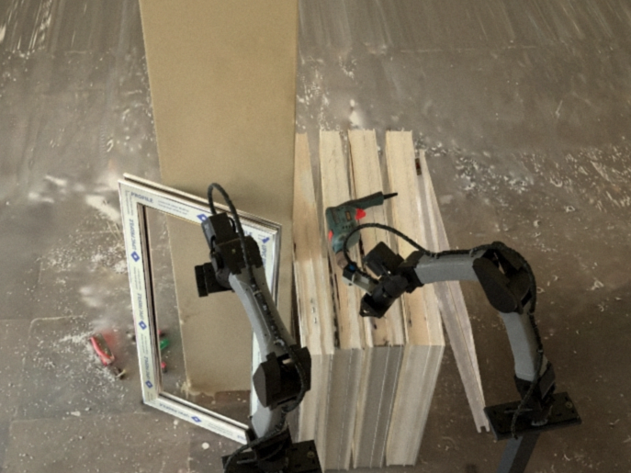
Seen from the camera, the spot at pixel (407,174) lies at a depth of 2.6 metres.
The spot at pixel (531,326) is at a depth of 1.8 metres.
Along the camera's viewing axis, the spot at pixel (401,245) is 2.3 metres out.
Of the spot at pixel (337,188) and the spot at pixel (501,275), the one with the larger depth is the spot at pixel (337,188).
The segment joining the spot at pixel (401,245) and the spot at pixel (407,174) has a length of 0.3 metres.
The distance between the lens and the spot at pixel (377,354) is 2.1 metres.
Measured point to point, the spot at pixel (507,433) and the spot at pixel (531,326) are 0.3 metres apart.
